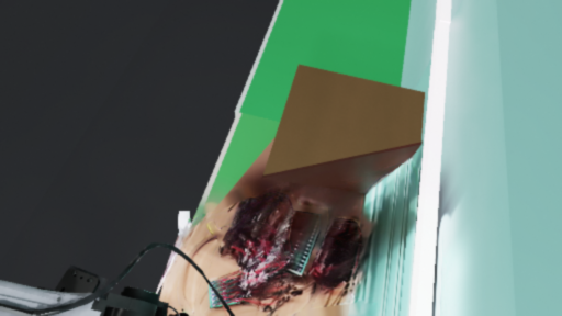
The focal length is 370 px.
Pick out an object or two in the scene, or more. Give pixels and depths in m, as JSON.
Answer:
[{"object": "brown box", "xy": [332, 143], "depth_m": 0.671}, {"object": "green work mat", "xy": [248, 142], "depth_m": 0.920}]

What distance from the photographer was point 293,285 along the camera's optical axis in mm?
746

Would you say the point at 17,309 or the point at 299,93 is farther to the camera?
the point at 299,93

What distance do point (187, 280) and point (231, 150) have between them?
31.5 cm

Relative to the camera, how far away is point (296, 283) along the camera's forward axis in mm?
748

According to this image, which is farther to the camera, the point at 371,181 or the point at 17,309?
the point at 371,181

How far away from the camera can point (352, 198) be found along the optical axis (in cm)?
85.4

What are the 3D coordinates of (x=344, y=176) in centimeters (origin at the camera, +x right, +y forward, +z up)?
(12.3, 72.1, -3.5)

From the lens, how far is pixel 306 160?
650 mm

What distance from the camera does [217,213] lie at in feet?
2.691

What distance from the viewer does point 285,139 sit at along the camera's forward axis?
0.670 m

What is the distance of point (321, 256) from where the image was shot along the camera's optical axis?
30.31 inches

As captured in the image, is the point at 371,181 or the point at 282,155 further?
the point at 371,181

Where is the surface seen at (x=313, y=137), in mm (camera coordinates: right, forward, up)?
(59, 675, 37)

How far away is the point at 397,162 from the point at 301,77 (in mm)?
257

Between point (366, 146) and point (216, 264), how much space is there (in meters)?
0.386

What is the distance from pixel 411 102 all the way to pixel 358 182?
19.2cm

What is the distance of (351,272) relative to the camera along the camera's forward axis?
76.4 centimetres
